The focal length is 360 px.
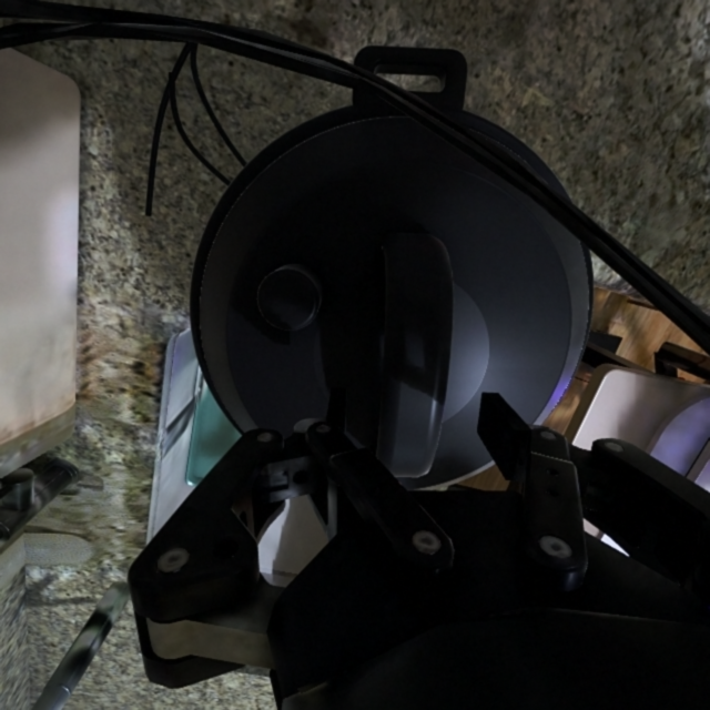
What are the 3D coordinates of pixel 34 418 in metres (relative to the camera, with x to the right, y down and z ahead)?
(-0.384, 0.076, 0.429)

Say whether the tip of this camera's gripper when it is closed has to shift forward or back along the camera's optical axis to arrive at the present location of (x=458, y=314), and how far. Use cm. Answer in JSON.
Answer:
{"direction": "forward", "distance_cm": 2.3}

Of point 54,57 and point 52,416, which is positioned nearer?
point 54,57

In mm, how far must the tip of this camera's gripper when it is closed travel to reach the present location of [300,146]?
151

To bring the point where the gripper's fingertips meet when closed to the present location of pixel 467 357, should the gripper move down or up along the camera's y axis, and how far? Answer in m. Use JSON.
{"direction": "up", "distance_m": 0.022}

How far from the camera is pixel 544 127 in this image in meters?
0.388

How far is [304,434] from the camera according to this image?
0.417ft

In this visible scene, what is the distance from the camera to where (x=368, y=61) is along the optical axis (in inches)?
7.67

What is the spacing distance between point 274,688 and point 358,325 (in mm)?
153

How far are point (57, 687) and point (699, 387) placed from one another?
0.811 metres

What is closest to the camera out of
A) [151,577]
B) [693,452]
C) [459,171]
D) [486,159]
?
[151,577]

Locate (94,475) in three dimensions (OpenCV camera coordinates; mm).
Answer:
(-386, 179, 531)

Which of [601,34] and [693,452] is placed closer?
[601,34]

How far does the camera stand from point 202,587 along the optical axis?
0.217 feet

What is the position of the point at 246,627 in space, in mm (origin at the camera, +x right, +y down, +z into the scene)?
(-20, 50, 66)

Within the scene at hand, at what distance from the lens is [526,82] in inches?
14.71

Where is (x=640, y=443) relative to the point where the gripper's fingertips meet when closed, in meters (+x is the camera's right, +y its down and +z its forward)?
(0.395, 0.107, 0.357)

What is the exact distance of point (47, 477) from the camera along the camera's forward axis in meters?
0.491

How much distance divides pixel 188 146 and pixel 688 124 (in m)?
0.540

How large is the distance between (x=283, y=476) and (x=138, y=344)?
0.436 meters

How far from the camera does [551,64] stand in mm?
369

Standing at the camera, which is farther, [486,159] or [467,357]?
[467,357]

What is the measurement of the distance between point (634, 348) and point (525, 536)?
1.682 meters

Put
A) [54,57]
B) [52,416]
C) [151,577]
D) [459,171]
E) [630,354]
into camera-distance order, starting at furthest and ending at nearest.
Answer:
1. [630,354]
2. [52,416]
3. [54,57]
4. [459,171]
5. [151,577]

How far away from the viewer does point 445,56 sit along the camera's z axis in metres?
0.194

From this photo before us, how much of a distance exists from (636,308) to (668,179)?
1158 millimetres

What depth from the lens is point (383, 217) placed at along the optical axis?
0.602ft
